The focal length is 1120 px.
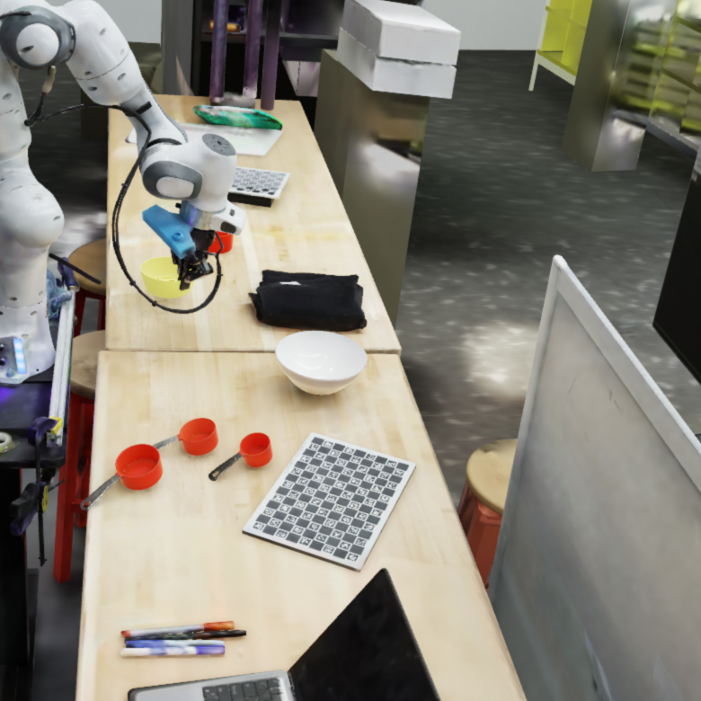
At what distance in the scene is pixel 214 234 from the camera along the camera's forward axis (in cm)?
223.5

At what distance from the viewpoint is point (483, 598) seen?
1.708 m

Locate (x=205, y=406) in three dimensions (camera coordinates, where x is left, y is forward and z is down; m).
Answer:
(0.267, 2.062, 0.103)

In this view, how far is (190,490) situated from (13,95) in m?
0.725

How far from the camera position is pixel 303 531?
1785mm

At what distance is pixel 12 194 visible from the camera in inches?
76.49

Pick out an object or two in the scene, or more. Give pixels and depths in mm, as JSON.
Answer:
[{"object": "white bowl", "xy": [314, 371], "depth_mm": 2177}, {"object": "black folded cloth", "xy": [288, 305], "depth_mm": 2332}, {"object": "yellow bowl", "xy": [163, 276], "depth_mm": 2416}]

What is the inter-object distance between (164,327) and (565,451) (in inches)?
35.43

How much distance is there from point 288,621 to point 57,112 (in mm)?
1006

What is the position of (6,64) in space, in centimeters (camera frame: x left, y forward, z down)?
(57.2, 185.5, -47.7)

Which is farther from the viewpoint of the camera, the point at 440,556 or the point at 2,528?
the point at 2,528

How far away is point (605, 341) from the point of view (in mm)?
1635

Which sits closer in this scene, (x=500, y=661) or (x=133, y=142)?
(x=500, y=661)

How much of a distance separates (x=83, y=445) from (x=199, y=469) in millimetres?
1168

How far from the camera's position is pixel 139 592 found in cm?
164.0

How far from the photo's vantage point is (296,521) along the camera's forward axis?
180.3 centimetres

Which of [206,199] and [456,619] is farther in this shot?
[206,199]

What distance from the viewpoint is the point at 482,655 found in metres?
1.608
